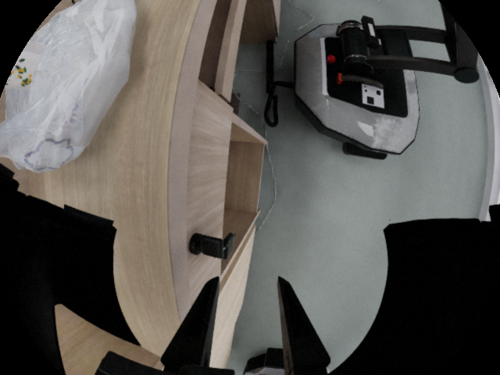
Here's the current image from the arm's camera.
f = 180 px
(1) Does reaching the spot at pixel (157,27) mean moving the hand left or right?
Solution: Left
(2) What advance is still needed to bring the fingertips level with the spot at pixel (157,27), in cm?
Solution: 1.8 cm
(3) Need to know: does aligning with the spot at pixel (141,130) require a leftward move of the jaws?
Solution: Yep
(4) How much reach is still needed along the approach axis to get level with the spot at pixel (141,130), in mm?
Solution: 9 mm
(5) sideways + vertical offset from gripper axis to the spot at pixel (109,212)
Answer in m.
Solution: 0.109 m left / 0.046 m up
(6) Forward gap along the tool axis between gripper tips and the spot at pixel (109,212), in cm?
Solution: 1.1 cm
